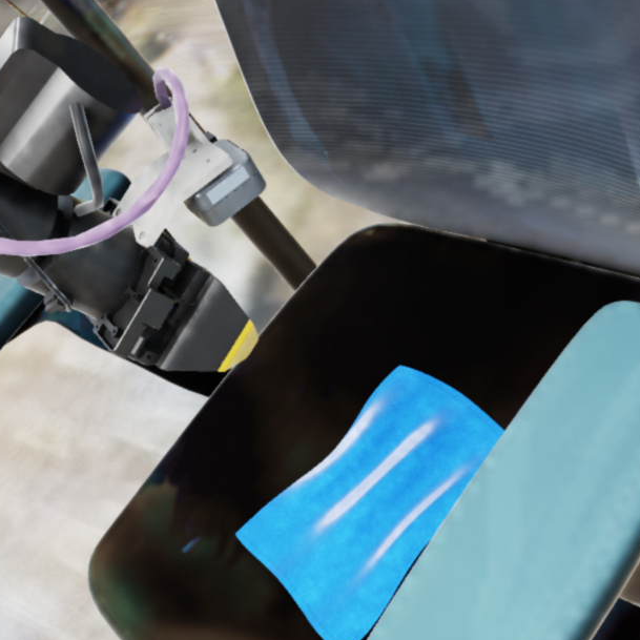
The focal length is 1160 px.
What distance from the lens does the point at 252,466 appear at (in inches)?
38.22

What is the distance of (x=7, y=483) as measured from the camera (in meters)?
2.135

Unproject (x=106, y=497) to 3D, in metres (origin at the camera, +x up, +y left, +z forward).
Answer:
(-0.301, 0.361, 1.960)

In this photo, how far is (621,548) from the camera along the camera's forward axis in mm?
482

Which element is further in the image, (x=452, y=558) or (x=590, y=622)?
(x=452, y=558)

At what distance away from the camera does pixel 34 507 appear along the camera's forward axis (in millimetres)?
2050

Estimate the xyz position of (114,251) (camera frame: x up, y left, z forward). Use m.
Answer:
(0.037, 0.113, 0.637)

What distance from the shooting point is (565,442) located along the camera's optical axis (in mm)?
527

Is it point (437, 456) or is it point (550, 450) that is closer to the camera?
point (550, 450)

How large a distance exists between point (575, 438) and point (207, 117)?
7.102 ft

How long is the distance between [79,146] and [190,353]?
151 millimetres

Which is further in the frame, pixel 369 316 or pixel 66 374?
pixel 66 374

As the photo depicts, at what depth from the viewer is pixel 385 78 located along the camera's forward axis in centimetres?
84.6

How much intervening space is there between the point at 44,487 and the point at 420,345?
1.277m

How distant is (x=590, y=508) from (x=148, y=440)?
5.112ft

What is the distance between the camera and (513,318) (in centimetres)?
93.1

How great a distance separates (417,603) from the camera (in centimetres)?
51.7

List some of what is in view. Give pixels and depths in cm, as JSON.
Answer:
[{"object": "blue cloth", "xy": [333, 538], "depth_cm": 86.8}]
